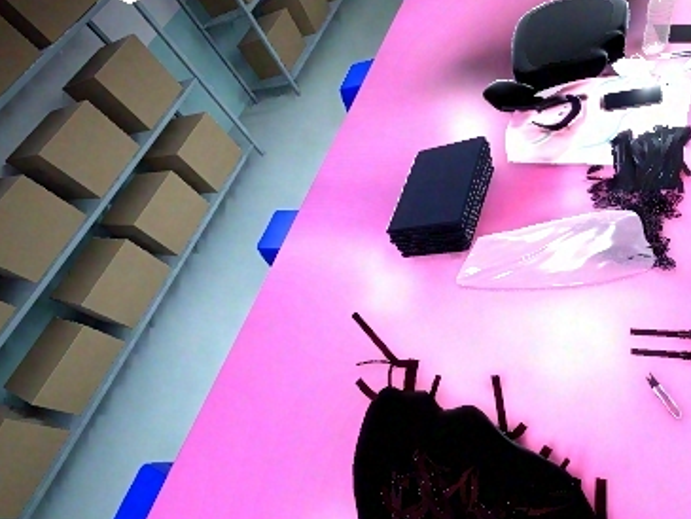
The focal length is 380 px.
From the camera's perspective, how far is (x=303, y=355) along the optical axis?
1.286m

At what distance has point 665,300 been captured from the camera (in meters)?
0.855

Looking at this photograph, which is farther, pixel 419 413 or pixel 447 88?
pixel 447 88

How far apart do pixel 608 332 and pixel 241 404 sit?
112.2cm

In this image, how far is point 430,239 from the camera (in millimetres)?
1174

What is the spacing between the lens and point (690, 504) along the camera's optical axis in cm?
64.5

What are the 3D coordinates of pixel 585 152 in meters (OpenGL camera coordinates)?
(0.763, 0.334, -1.177)

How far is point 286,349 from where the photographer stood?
4.379 ft

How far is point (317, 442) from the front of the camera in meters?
1.088

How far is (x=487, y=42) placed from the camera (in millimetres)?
1770

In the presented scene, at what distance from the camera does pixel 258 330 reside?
1.451m

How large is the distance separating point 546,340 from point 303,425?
0.735 metres

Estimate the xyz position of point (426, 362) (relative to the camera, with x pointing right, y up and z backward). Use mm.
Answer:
(235, -298, -1060)

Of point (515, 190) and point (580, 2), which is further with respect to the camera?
point (580, 2)

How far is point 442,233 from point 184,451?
111.5 centimetres

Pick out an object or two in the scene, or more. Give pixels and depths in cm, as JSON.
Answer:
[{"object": "clear plastic bag", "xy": [527, 249], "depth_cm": 106.0}, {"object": "pale cloth", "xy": [568, 148], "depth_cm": 121.0}, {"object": "black rounded panel", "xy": [538, 48], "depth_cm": 145.6}, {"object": "white sheet", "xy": [680, 105], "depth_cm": 111.7}]

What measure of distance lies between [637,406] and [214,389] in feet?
4.187

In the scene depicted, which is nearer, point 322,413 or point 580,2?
point 322,413
